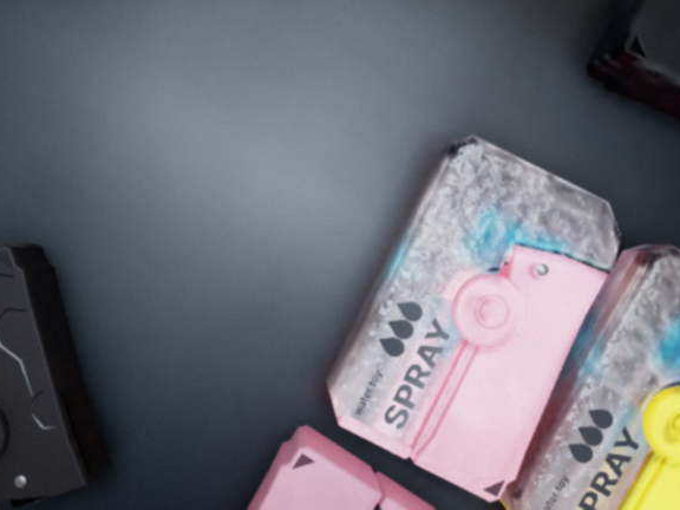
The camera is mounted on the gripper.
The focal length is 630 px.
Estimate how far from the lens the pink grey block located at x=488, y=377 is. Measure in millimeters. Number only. 179
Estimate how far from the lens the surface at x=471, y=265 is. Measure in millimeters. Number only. 179
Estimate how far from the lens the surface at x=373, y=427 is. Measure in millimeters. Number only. 178
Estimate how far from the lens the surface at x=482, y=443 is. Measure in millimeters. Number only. 179
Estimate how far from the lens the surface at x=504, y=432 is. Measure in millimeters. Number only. 179
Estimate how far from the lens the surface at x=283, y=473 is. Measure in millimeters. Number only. 175
